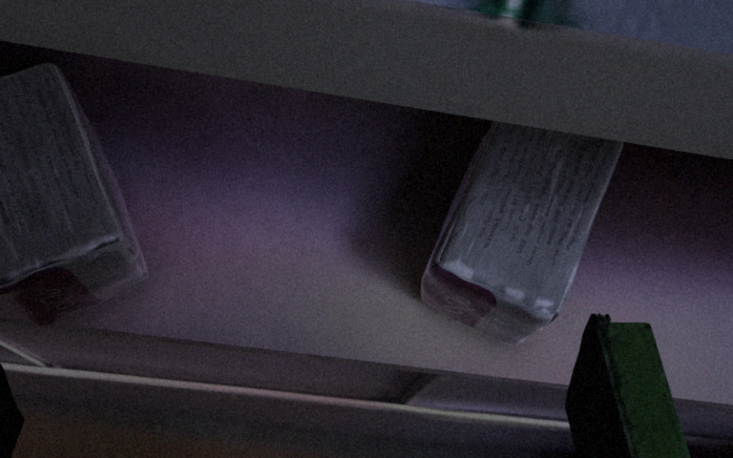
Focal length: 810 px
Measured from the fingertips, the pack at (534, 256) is 24.5 cm away.
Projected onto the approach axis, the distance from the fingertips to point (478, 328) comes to 18.6 cm.
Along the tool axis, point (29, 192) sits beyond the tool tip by 18.3 cm.
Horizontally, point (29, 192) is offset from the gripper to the left.
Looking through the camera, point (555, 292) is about 35.6 cm away.
